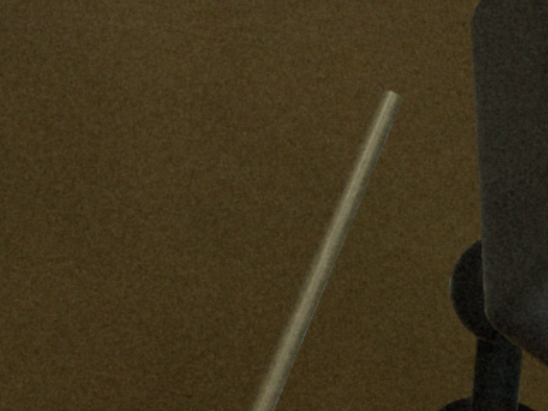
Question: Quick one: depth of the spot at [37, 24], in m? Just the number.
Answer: 1.22

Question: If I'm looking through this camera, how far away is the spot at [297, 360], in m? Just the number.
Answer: 1.25

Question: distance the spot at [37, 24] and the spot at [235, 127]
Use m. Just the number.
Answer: 0.17

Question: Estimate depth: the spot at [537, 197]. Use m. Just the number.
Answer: 0.33

